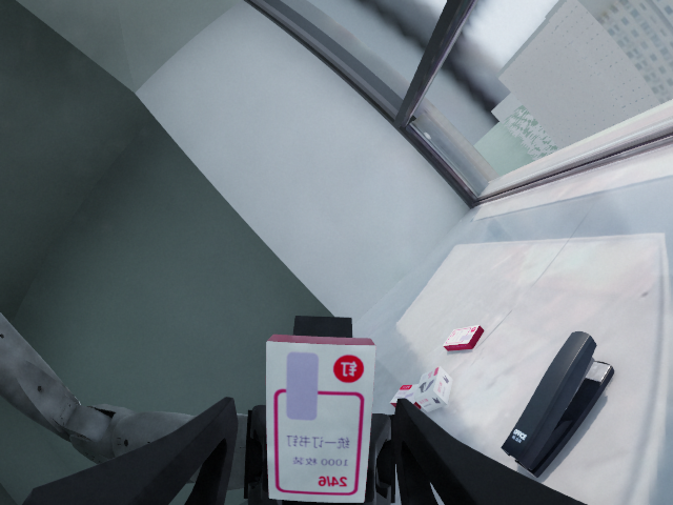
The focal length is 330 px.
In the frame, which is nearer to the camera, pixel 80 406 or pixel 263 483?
pixel 263 483

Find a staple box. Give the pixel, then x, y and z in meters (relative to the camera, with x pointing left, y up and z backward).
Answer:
[314,403], at (0.008, -0.053, -0.109)

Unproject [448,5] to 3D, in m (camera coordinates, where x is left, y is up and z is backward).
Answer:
(-0.229, 0.505, -0.528)

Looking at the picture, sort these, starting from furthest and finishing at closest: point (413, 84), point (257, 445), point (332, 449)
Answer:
point (413, 84)
point (257, 445)
point (332, 449)

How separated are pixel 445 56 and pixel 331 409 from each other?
2.854 ft

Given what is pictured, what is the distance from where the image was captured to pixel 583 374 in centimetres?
20.8

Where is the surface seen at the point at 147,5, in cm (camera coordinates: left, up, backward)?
(74.5, 97.3, -91.6)

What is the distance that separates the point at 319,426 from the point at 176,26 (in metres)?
1.637

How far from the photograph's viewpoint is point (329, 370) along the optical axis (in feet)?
0.362

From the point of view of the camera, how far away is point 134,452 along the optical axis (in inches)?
2.17

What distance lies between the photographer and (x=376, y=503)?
0.131 meters

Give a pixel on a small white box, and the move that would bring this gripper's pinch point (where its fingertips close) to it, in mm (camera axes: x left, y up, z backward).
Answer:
(425, 394), offset (-125, -132, -301)

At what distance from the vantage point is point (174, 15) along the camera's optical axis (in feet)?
3.487

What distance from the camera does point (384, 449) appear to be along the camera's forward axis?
17.6 centimetres

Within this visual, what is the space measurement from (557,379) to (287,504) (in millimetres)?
219

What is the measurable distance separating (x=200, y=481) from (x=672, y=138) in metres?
0.676

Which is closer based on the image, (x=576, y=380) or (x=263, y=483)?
(x=263, y=483)

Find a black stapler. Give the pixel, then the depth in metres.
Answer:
(576, 384), 0.207 metres

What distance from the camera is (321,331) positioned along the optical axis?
23.2 centimetres

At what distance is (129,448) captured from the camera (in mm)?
328
